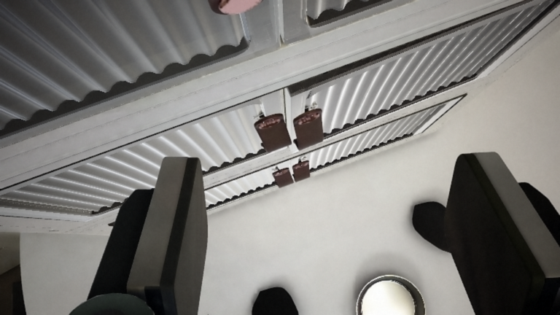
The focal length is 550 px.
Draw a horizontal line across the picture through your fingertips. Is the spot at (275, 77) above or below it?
Above
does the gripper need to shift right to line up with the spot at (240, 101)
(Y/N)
N
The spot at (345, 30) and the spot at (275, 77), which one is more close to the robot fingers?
The spot at (345, 30)
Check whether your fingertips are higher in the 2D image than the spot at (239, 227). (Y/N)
Y
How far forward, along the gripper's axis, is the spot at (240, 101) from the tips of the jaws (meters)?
0.172 metres
